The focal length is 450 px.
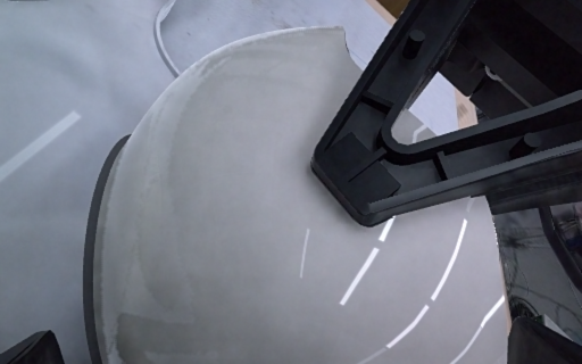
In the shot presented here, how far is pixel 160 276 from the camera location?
77 millimetres

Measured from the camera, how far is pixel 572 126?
76 mm

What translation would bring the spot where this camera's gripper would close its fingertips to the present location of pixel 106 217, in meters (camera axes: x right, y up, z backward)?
(-0.038, 0.028, -0.001)

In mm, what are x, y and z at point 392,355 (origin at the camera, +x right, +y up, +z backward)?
(15, -25, -66)

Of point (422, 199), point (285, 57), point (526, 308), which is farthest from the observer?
point (526, 308)

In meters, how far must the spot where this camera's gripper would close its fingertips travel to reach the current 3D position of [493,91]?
0.10

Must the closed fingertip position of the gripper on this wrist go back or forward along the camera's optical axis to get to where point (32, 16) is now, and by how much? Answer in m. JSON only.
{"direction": "forward", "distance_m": 0.110}

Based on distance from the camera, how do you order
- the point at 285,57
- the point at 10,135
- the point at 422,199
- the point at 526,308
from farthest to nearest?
the point at 526,308 > the point at 10,135 > the point at 285,57 > the point at 422,199

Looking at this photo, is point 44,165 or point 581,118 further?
point 44,165

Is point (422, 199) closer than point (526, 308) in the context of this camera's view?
Yes

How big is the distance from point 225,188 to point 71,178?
5.05 inches

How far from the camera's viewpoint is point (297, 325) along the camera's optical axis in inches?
2.62

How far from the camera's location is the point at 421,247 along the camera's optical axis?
0.224 feet

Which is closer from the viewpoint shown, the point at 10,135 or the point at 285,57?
the point at 285,57

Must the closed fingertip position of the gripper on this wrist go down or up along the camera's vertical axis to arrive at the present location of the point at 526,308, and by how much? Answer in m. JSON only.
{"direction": "down", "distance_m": 0.457}

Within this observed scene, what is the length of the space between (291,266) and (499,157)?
3.8 cm

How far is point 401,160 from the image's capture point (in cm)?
7.0

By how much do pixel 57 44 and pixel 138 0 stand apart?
68 millimetres

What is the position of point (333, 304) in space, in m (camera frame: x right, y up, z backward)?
(0.006, -0.018, -0.066)

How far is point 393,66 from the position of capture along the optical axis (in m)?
0.08

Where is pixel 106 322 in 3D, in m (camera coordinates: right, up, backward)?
(-0.038, -0.029, -0.092)

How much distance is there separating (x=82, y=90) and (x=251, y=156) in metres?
0.16

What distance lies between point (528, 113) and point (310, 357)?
50 mm

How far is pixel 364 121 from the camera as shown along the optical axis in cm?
7.5

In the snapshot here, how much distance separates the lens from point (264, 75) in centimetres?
8.7

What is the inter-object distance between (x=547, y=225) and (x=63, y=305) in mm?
214

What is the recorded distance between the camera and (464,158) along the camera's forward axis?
0.07 m
